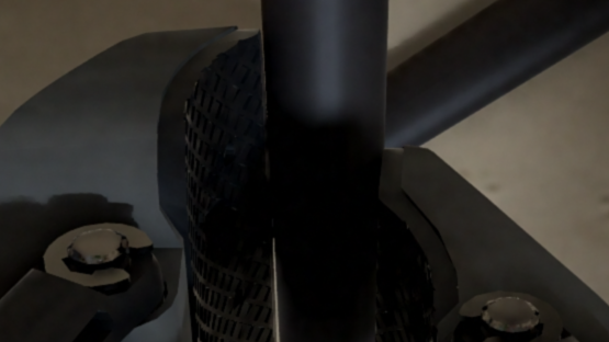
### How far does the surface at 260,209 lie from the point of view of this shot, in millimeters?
138

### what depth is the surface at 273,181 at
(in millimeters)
151

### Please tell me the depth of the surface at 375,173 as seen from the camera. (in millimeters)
149

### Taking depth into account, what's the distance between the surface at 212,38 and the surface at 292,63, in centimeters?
1.2

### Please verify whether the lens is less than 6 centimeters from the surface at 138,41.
No.

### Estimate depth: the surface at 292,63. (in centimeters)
13.4

